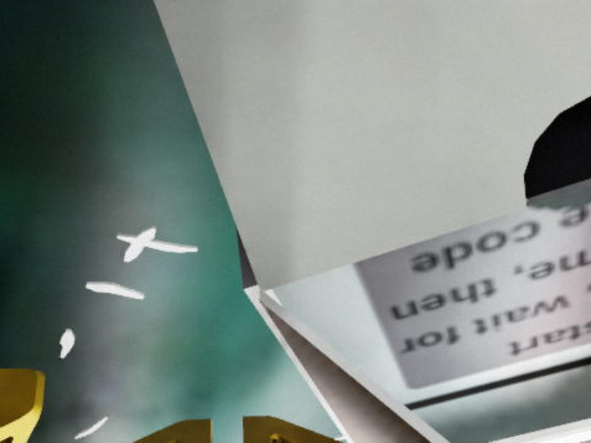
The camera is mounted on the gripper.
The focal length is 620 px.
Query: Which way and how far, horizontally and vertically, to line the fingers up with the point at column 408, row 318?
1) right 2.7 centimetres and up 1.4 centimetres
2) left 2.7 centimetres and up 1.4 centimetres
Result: 1) right 2.7 centimetres and up 1.4 centimetres
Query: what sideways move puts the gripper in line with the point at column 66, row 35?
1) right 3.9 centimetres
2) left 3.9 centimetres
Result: 2) left 3.9 centimetres
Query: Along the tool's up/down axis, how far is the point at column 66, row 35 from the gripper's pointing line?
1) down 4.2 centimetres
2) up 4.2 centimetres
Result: 2) up 4.2 centimetres
